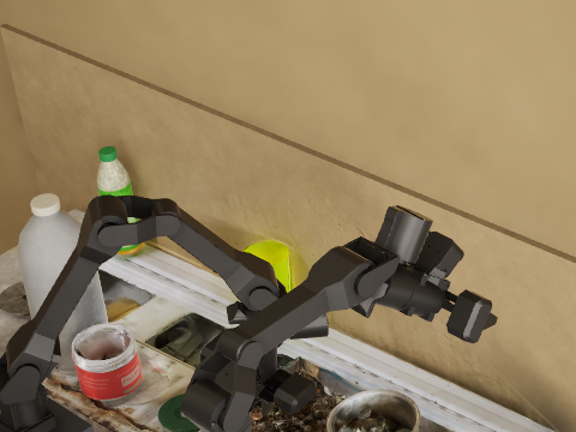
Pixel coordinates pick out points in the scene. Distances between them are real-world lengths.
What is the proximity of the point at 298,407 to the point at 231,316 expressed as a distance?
17.5cm

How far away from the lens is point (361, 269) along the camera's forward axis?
11.576ft

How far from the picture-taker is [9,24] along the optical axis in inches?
187.02

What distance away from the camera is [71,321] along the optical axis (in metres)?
4.37

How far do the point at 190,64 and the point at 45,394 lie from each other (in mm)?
612

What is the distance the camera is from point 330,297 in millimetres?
3523

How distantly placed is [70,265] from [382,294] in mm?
612

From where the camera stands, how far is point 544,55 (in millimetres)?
3737

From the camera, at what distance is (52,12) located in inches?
182.10

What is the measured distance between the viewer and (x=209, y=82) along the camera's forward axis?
4.38m

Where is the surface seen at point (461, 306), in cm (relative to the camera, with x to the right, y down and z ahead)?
(22.9, 11.9, 362.0)

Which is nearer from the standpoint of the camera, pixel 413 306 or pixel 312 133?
pixel 413 306

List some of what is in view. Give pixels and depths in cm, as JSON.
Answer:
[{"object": "red jar", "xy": [95, 347], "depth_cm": 440.6}, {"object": "round container", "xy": [395, 403], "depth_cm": 407.7}]

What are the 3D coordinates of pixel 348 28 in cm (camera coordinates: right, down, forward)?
(8.9, -27.6, 403.4)

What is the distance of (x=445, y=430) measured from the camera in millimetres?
4101

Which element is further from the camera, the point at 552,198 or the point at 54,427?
the point at 54,427

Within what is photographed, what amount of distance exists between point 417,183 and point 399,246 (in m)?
0.53

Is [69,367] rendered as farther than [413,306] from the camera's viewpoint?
Yes
